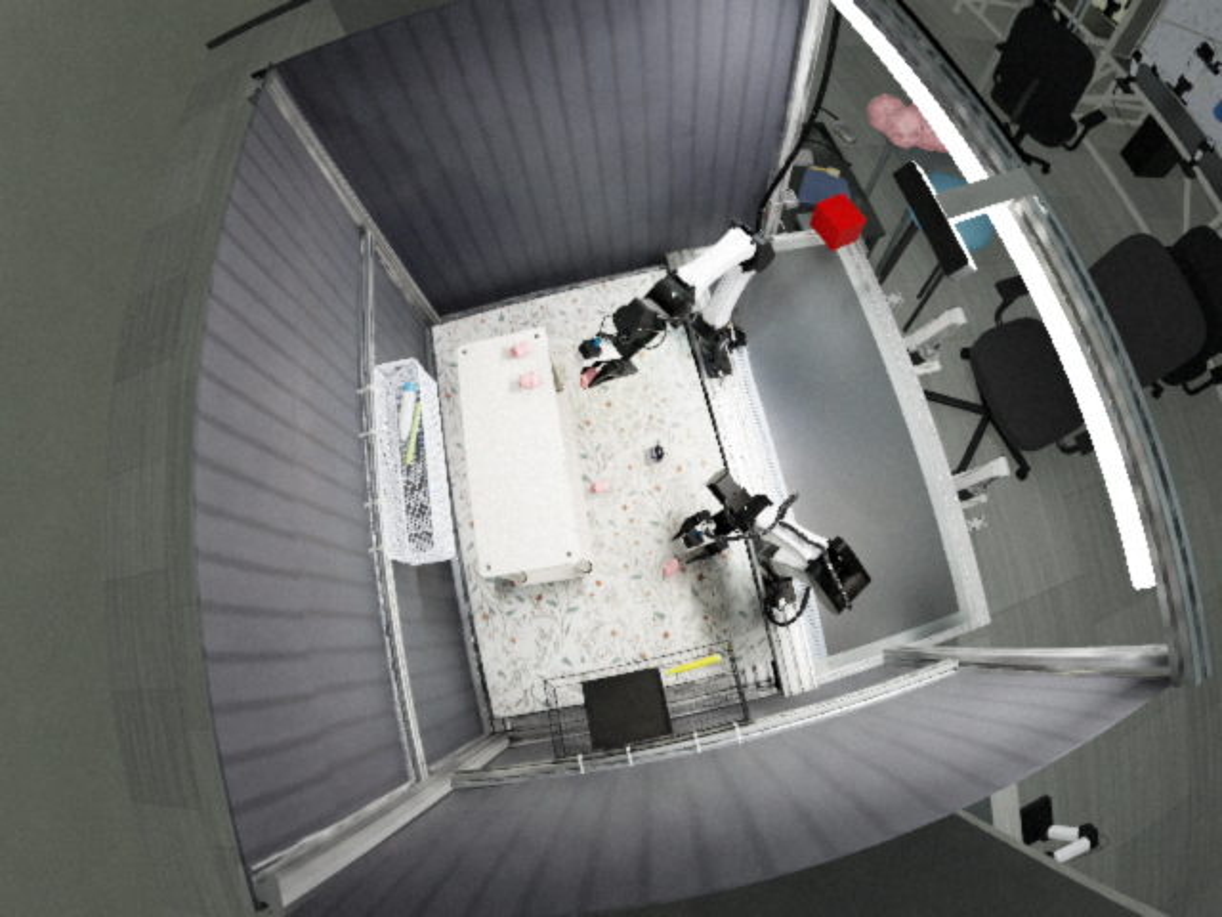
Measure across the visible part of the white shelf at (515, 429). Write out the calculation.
True span ≈ 57.4 cm
Opposite edges: (501, 336), (539, 582)
Span in the image = sqrt((539 - 501)^2 + (582 - 336)^2) = 249 px
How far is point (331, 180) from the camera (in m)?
1.015
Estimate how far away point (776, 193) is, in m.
1.366
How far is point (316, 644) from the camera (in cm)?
72.5
